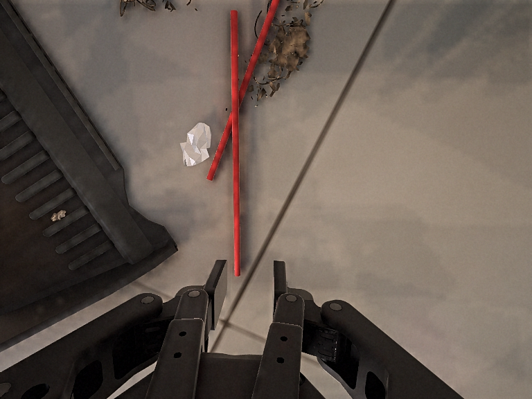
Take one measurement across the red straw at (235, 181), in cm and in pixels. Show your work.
Real span ≈ 21.4 cm
Edges: (234, 9), (236, 276)
Apparent span = √((236 - 234)² + (276 - 9)²) = 267 px
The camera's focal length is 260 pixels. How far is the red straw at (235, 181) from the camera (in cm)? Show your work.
Depth = focal length × real span / apparent span = 260 × 21.4 / 267 = 20.8 cm
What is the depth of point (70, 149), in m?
0.220
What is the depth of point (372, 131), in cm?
22.0
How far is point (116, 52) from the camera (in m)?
0.211
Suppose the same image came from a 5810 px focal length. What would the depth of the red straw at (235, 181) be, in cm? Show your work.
Depth = focal length × real span / apparent span = 5810 × 21.4 / 267 = 465.7 cm
